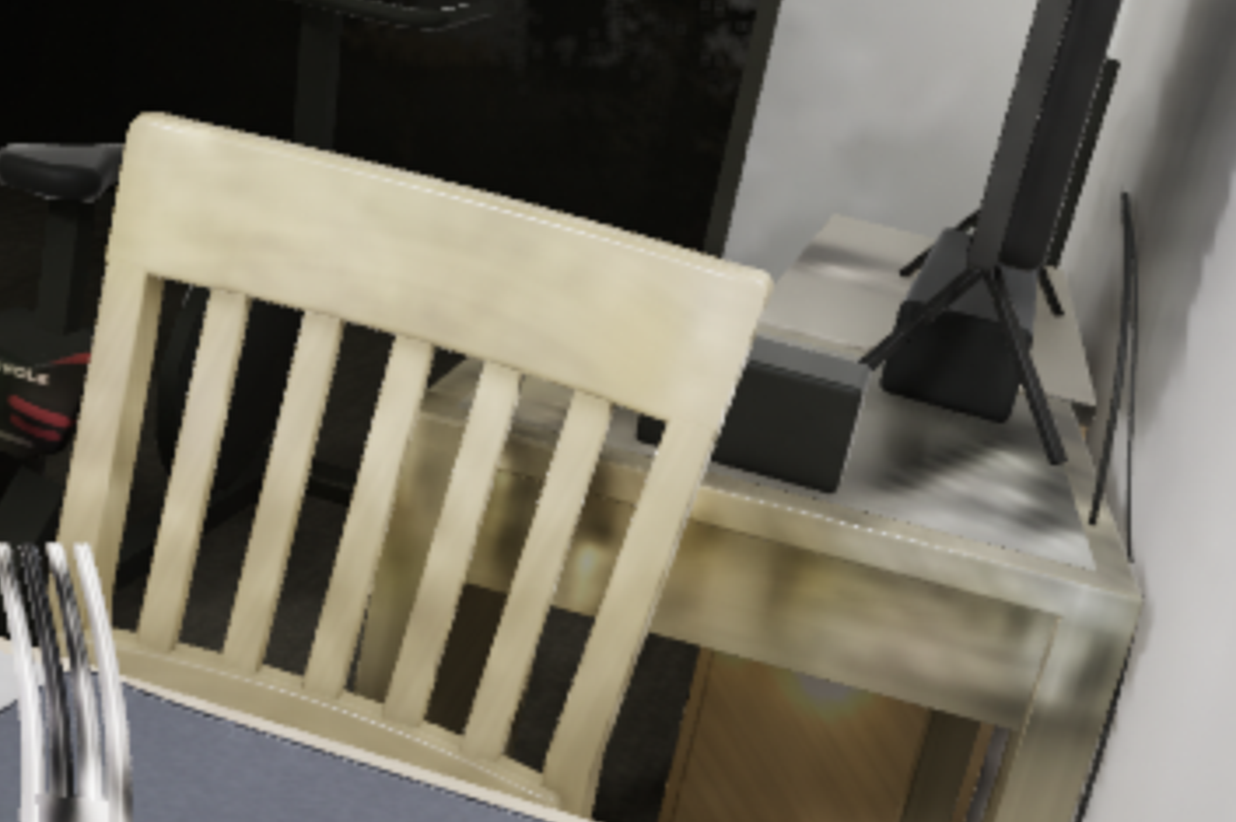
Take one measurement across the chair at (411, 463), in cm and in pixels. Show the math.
Real span ≈ 40.3 cm
Endpoints: (87, 364), (678, 546)
Span in the image = sqrt((678 - 87)^2 + (546 - 364)^2) = 618 px
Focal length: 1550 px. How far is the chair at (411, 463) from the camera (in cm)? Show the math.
Distance from the camera = focal length * real span / span in the image = 1550 * 40.3 / 618 = 101.1 cm
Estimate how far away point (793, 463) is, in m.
1.082
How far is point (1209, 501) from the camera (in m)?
0.959
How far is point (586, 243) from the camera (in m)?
0.954
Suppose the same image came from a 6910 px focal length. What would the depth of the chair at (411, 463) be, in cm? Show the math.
Distance from the camera = focal length * real span / span in the image = 6910 * 40.3 / 618 = 450.6 cm
